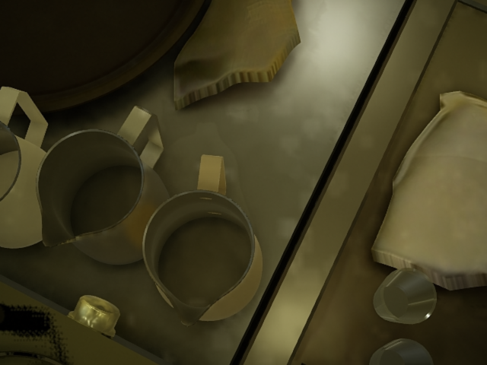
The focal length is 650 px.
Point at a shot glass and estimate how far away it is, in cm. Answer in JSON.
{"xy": [401, 298], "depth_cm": 52.0}
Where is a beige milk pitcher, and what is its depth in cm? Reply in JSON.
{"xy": [191, 271], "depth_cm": 52.2}
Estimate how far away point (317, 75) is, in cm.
57.1
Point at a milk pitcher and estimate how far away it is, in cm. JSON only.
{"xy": [100, 192], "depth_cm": 54.0}
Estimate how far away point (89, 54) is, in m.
0.57
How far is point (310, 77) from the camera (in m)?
0.57
